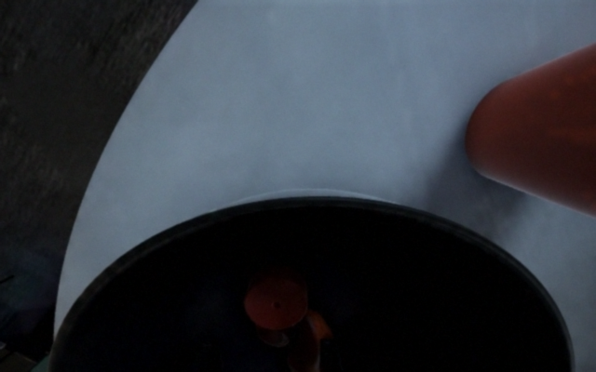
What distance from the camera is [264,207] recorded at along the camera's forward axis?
0.04 m

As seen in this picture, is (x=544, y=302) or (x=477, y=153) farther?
(x=477, y=153)

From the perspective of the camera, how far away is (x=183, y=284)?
0.10m

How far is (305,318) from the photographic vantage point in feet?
0.39

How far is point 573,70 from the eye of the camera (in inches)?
2.46

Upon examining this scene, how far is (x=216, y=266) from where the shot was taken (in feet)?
0.37

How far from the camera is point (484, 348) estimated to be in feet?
0.27

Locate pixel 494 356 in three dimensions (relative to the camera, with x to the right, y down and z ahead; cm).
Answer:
(8.3, 7.2, 7.9)

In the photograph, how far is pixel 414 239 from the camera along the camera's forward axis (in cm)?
8.9

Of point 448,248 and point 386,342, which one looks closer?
point 448,248

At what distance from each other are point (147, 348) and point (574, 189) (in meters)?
0.18

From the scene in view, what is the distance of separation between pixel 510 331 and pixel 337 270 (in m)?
0.07

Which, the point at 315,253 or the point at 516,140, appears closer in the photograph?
the point at 516,140

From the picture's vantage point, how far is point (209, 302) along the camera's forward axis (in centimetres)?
11.6

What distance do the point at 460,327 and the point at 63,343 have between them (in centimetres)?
15.3

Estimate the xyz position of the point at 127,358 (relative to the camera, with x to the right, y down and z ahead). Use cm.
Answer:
(-7.3, 7.4, 8.1)

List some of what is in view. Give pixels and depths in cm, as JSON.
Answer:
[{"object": "red cylinder", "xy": [269, 301], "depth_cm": 11.1}]

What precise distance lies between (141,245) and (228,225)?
50 mm
